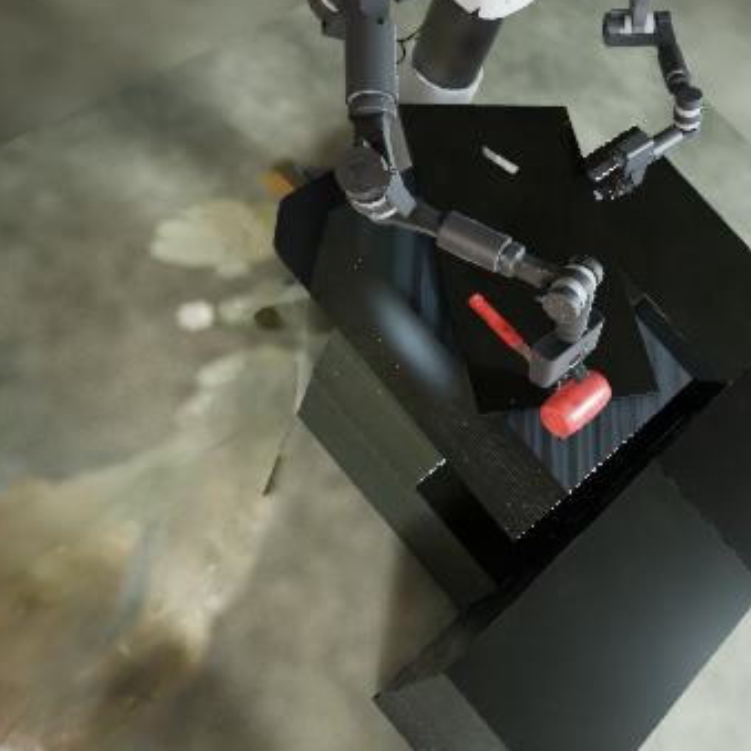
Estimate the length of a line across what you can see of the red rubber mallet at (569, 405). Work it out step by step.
True size ≈ 13.3 cm
Edge pixels: (547, 428), (600, 375)
Apparent size = √((600 − 547)² + (428 − 375)²) = 75 px
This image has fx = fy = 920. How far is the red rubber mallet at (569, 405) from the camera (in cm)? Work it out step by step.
Distance from the camera = focal length × true size ÷ apparent size = 920 × 13.3 ÷ 75 = 163.1 cm
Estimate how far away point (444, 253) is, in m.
1.777
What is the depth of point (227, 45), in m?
2.974
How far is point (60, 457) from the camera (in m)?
2.285
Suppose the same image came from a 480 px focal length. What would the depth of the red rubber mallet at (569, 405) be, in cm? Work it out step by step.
Distance from the camera = focal length × true size ÷ apparent size = 480 × 13.3 ÷ 75 = 85.1 cm
